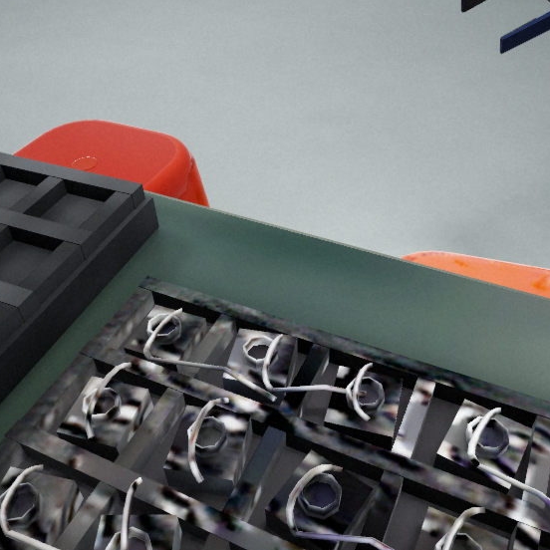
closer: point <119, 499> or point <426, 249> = point <119, 499>
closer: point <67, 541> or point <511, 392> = point <67, 541>
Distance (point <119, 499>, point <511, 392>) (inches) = 6.2
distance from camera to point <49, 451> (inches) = 9.0
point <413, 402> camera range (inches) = 9.4
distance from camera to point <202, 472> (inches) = 8.5
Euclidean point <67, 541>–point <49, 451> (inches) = 1.5
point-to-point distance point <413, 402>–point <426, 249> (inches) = 50.6
